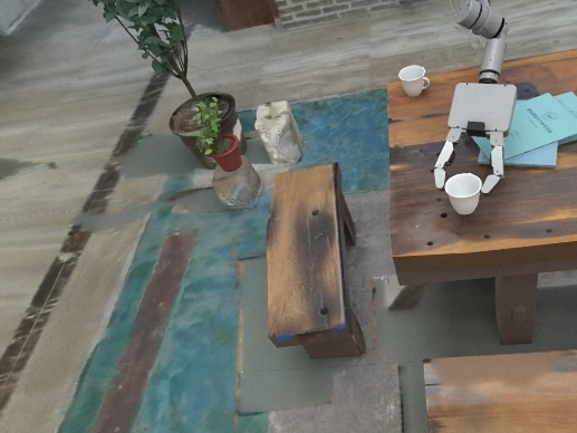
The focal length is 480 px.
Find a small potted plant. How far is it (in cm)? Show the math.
Location: (224, 143)
Opposite edges: (198, 111), (233, 170)
Span in pixels = √((233 - 198)² + (170 - 111)²) = 69 px
Real span ≈ 33.9 cm
Depth = focal length × real span / span in pixels = 480 × 33.9 / 69 = 235.8 cm
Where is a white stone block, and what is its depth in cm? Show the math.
Location: (282, 148)
Opposite edges: (266, 102), (290, 161)
Span in pixels = √((290 - 266)² + (161 - 102)²) = 64 px
Real span ≈ 34.4 cm
Depth = focal length × real span / span in pixels = 480 × 34.4 / 64 = 258.0 cm
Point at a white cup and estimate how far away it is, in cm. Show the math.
Location: (465, 203)
Opposite edges: (463, 174), (463, 213)
Span in pixels = 213 - 174 = 39 px
Real span ≈ 10.4 cm
Depth = focal length × real span / span in pixels = 480 × 10.4 / 39 = 128.0 cm
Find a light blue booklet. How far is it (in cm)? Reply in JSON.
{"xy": [541, 155], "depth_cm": 136.7}
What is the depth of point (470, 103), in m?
1.234
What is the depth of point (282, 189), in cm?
200.5
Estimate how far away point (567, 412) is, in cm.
122.8
